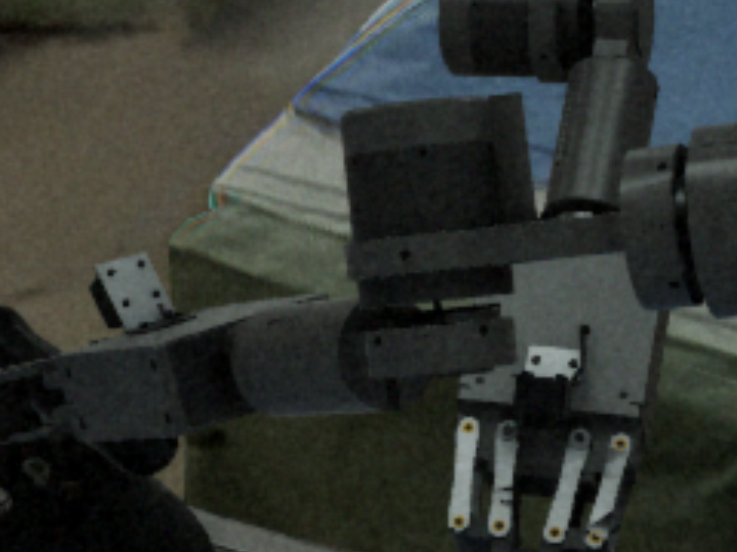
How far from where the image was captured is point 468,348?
99.9cm

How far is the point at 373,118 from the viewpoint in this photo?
3.292 ft

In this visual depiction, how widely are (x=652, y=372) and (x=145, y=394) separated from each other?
0.906 feet

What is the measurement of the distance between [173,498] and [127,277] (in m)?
0.197

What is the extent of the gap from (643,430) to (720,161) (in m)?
0.335

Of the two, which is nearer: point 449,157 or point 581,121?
point 449,157

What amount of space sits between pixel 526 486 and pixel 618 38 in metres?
0.245

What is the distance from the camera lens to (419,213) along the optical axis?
3.273 ft

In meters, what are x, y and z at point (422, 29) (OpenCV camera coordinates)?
(0.050, -0.231, 2.510)

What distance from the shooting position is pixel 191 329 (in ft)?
3.772

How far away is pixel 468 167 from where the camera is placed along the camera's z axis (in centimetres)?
100.2

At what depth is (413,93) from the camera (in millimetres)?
2429

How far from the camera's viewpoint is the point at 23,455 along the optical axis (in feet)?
4.472

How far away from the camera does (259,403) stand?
3.643ft

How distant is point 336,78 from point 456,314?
149.6cm

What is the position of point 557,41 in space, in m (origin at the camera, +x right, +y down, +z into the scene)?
(0.097, -0.120, 1.379)

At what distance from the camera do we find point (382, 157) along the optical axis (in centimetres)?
100.2

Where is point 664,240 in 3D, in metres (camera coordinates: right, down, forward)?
(0.107, -0.013, 0.967)

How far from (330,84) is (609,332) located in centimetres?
121.7
